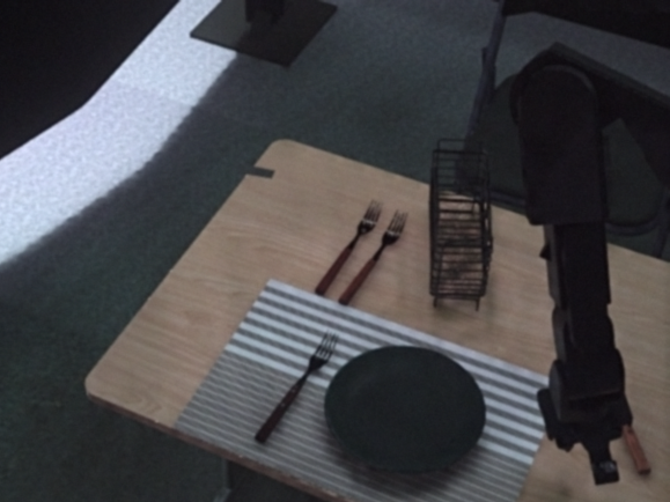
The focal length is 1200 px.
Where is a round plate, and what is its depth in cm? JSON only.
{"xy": [394, 419], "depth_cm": 159.5}
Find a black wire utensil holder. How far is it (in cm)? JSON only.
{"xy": [433, 238], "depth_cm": 170.6}
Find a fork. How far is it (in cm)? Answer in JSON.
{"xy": [260, 435], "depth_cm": 157.2}
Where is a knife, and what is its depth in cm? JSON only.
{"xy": [631, 434], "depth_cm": 157.7}
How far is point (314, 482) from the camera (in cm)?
153.4
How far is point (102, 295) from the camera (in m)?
2.58
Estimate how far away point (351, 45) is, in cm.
322.1
